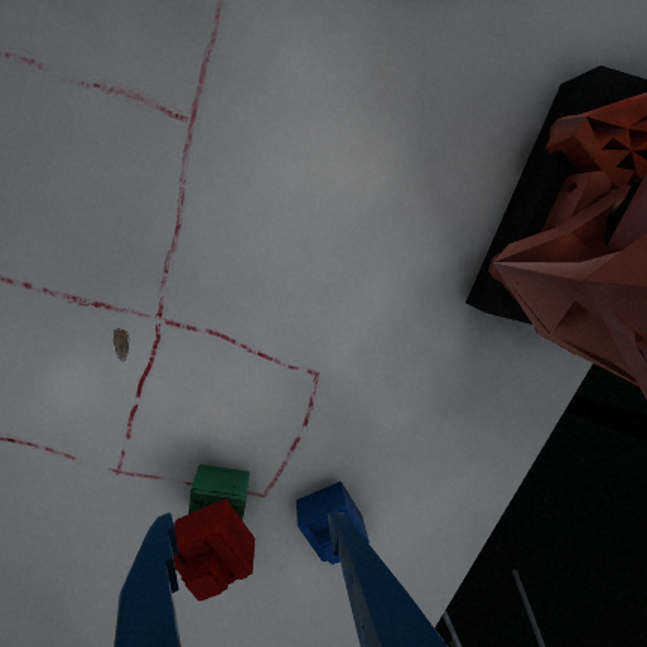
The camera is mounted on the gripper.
1. Along the gripper's pointing direction, would the red block at pixel (223, 554) lie beyond a 1 cm advance? Format: JSON
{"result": true}
2. Along the gripper's pointing direction, would the surface at (355, 108) lie beyond a 4.5 cm advance? Format: JSON
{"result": true}
3. Along the gripper's pointing direction, would the surface at (462, 370) lie beyond a 10 cm advance? Format: JSON
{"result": false}
4. Tell me the sideways offset of the red block at pixel (223, 554) relative to the end effector. Use cm. Format: JSON Count right as positive.
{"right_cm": -2.7}
5. Left/right offset of the surface at (355, 108) with respect to the end effector (cm)? Format: JSON Positive means right.
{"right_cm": 3.3}
6. Sideways and up-down adjustment to point the claw at the surface at (462, 370) (cm)? Format: JSON Positive means right and up.
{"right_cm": 10.1, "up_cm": 1.2}
